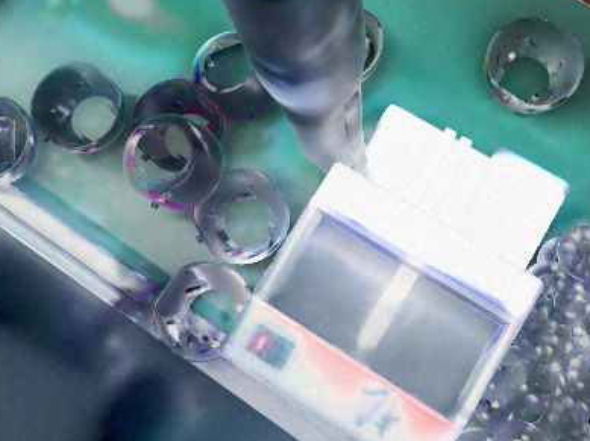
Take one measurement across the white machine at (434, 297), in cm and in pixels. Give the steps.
Actual size ≈ 13.0 cm
Edge pixels: (301, 213), (510, 345)
Apparent size = √((510 - 301)² + (345 - 213)²) = 247 px
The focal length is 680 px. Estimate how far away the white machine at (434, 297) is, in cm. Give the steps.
Distance = focal length · actual size / apparent size = 680 · 13.0 / 247 = 35.8 cm
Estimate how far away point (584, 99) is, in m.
0.537
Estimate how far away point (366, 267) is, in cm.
39.1
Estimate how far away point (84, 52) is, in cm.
57.4
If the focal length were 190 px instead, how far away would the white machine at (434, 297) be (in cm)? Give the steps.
Distance = focal length · actual size / apparent size = 190 · 13.0 / 247 = 10.0 cm
